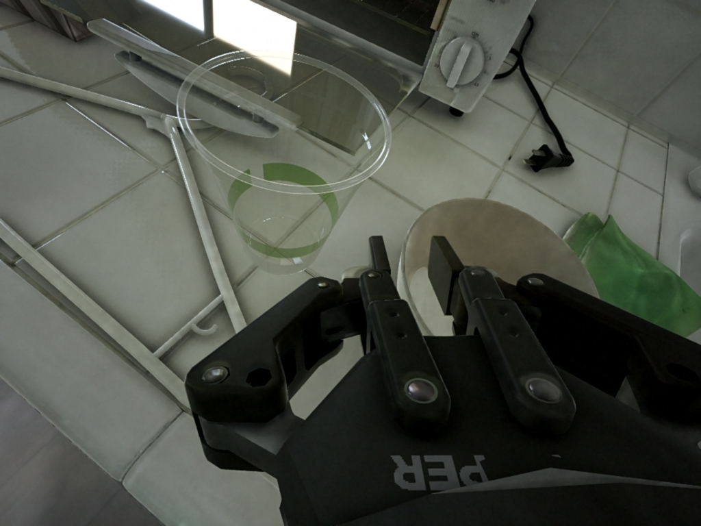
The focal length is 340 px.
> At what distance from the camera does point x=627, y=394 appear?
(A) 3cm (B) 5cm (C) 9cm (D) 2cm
C
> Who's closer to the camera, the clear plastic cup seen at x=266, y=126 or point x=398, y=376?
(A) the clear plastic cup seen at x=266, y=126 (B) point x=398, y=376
B
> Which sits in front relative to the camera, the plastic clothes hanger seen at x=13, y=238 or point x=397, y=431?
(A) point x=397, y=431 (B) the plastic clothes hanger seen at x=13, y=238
A
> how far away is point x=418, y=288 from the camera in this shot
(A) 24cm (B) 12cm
A
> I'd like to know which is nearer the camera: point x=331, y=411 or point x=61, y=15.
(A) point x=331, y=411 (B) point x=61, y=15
A
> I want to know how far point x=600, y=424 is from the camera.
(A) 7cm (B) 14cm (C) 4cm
A
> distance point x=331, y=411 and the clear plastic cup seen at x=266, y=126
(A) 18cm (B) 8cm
A
